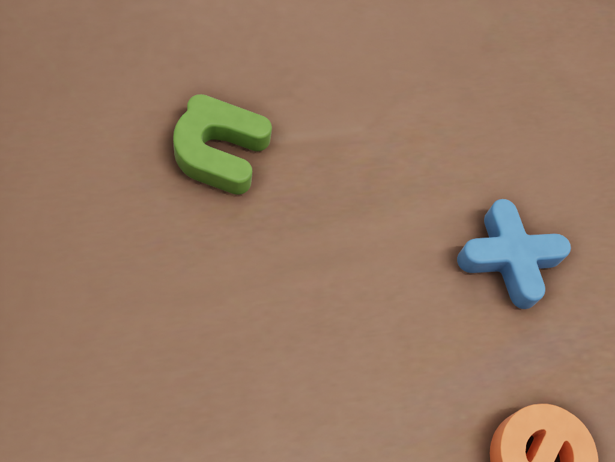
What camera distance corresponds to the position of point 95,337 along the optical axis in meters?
0.20

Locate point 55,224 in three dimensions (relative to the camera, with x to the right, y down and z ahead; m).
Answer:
(-0.070, -0.002, 0.217)

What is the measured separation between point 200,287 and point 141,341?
0.02 meters

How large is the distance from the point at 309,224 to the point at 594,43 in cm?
12.3

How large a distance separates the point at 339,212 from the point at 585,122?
8.9 centimetres

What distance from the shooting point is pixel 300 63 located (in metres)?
0.25

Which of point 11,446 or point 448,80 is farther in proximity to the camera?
point 448,80

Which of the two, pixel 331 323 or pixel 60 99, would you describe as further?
pixel 60 99

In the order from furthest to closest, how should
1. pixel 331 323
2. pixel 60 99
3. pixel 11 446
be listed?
pixel 60 99 → pixel 331 323 → pixel 11 446

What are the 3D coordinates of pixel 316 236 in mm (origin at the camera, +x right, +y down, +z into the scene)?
(3, 2, 225)

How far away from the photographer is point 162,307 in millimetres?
211

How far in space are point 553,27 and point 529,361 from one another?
0.12m

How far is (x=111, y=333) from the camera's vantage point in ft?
0.68

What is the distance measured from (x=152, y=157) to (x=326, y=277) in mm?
62

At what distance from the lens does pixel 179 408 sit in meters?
0.20

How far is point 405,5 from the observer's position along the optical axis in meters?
0.27

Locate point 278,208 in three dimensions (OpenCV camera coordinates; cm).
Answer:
(-0.8, -0.7, 22.7)

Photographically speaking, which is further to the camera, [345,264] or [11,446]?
[345,264]

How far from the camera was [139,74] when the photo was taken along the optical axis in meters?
0.24

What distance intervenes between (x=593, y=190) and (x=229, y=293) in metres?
0.12

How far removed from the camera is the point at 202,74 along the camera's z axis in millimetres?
244

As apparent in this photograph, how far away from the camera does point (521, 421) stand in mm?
199

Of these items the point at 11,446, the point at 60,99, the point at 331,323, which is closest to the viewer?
the point at 11,446
